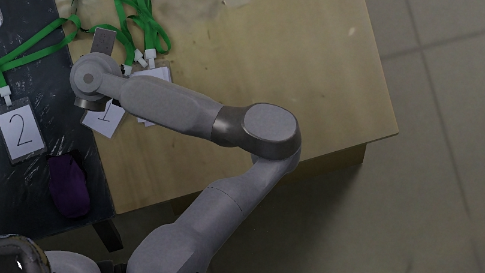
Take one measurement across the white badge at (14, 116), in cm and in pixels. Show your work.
Physical size ≈ 15.2 cm
Opposite edges: (4, 86), (29, 157)
Apparent size = sqrt((29 - 4)^2 + (157 - 86)^2) = 75 px
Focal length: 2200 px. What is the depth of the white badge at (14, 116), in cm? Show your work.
Distance = focal length * physical size / apparent size = 2200 * 15.2 / 75 = 445.9 cm
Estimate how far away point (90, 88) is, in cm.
398.1
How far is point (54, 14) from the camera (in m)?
4.44
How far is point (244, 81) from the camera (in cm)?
439.1
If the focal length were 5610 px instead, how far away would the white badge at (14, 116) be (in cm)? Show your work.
Distance = focal length * physical size / apparent size = 5610 * 15.2 / 75 = 1137.0 cm
